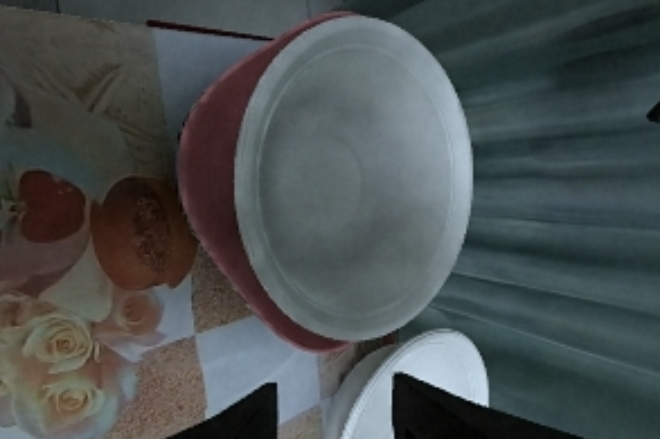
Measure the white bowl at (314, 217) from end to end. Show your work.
Actual span ≈ 13.2 cm
Endpoints: (353, 15), (353, 342)
Span in the image = 342 - 15 = 327 px
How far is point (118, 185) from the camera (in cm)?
15.6
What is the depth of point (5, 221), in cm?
13.6
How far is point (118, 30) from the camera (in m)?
0.151
